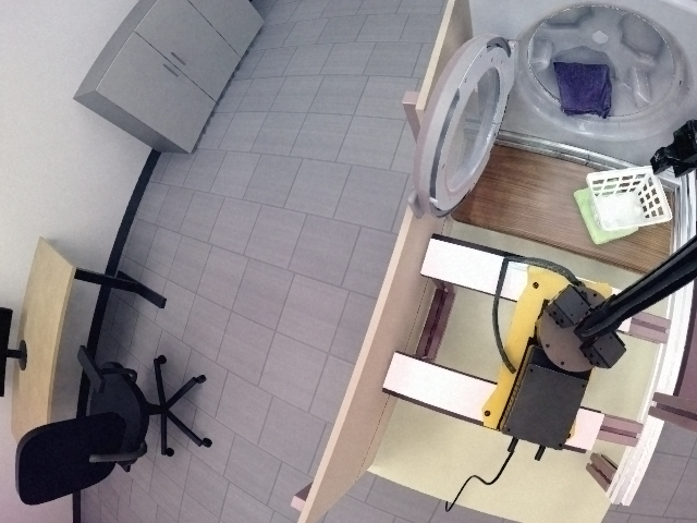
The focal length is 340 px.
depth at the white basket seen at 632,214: 46.1 centimeters.
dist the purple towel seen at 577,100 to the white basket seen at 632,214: 22.1 centimeters.
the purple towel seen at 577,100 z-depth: 43.8 centimeters.
